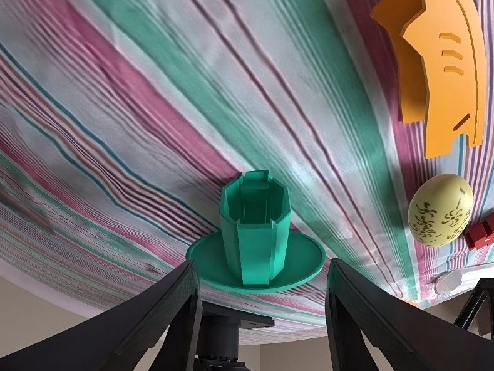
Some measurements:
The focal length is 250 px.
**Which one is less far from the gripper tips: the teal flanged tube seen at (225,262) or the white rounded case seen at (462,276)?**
the teal flanged tube

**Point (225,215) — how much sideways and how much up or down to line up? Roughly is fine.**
1 cm to the left / 2 cm up

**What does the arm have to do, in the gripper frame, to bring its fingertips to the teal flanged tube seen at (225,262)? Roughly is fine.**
2 cm to the left / 3 cm down / 4 cm forward

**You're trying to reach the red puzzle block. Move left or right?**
right

